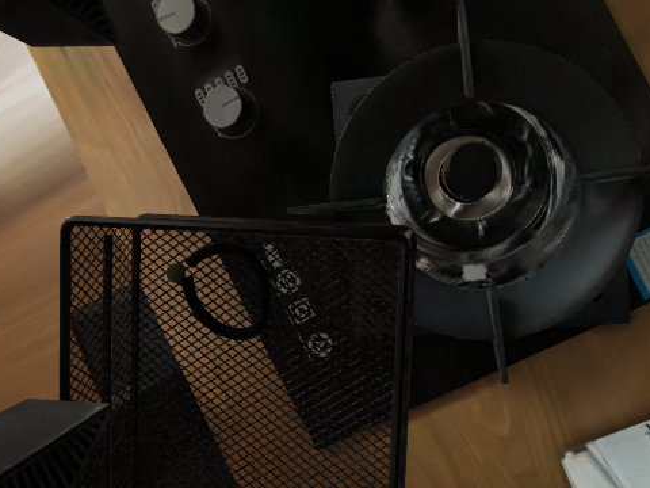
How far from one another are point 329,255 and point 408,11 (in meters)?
0.36

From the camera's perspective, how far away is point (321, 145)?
1.708 ft

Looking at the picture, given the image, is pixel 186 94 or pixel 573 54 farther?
pixel 186 94

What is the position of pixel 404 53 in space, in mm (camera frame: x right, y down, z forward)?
(70, -168, 502)

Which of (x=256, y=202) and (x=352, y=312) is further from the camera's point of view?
(x=256, y=202)

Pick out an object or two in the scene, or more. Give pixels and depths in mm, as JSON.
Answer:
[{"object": "stove fixture", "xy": [592, 267], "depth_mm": 443}, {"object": "black ring handle", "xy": [187, 282], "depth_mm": 224}]

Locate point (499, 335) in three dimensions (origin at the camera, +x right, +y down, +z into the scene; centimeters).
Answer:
(13.3, 7.0, 43.5)

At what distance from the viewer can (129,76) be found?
21.72 inches

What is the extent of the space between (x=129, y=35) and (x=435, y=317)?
1.282ft

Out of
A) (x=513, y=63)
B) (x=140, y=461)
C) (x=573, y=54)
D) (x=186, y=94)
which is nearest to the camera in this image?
(x=140, y=461)

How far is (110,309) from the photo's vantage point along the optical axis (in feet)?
0.71

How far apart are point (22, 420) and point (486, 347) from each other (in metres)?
0.42

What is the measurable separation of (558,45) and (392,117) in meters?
0.16

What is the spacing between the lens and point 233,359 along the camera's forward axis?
9.02 inches

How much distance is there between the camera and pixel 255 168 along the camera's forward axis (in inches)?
21.00

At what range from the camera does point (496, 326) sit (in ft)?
1.43

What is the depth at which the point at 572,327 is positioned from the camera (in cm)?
48.9

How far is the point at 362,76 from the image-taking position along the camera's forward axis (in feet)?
1.67
